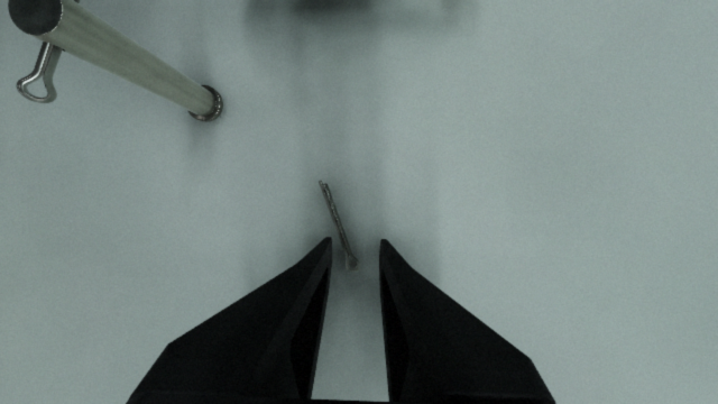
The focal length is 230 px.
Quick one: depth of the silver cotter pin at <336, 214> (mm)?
118mm

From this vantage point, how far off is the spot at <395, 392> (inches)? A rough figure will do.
3in

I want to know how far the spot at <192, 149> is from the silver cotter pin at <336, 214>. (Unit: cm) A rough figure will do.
8cm

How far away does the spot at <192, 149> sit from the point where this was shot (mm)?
120mm

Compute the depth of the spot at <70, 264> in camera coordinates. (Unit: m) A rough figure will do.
0.12m

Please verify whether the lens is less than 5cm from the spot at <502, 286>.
no

